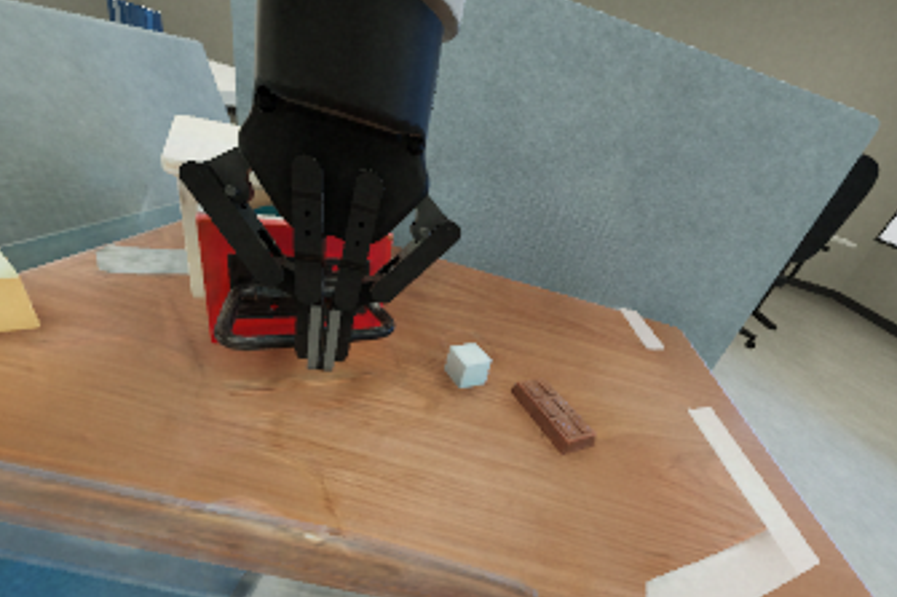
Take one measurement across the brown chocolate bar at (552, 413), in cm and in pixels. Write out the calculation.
Real size ≈ 6.6 cm
Edge pixels: (524, 380), (582, 449)
Apparent size = √((582 − 524)² + (449 − 380)²) = 90 px
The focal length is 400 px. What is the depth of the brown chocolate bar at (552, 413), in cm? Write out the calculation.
Distance from the camera = focal length × real size ÷ apparent size = 400 × 6.6 ÷ 90 = 29.3 cm
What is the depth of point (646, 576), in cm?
20.9
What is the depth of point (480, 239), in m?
0.506
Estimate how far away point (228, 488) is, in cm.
18.7
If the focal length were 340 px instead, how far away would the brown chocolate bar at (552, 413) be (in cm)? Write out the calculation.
Distance from the camera = focal length × real size ÷ apparent size = 340 × 6.6 ÷ 90 = 24.9 cm
